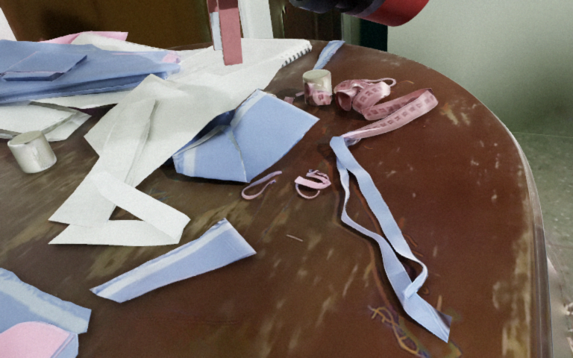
The z-distance from the camera to the white folded paper strip seen at (171, 221) is 0.33 meters.
Seen from the camera, the pink looped fabric trimmings seen at (299, 179) lie at a depth of 0.37 meters.
The scene depth at the small cylinder seen at (36, 145) is 0.45 meters.
From the viewpoint of this photo, the blue fabric seen at (64, 351) is 0.25 meters away.
From the viewpoint of this photo, pixel (163, 147) is 0.42 meters away.
The thin blue strips seen at (344, 156) are at a depth of 0.39 meters.
